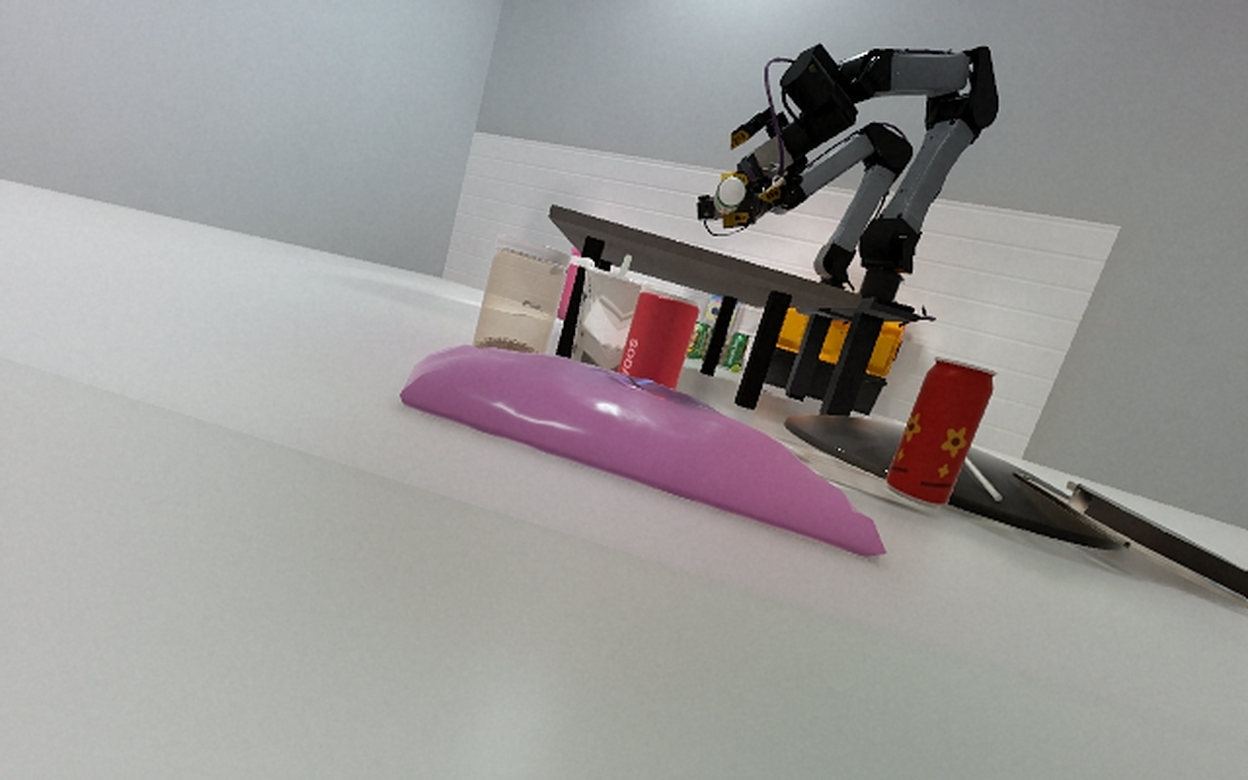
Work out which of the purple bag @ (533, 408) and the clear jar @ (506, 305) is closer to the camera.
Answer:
The purple bag.
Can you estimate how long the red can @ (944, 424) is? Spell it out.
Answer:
One hundred forty millimetres.
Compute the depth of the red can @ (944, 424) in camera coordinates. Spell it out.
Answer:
Four hundred eighty millimetres.
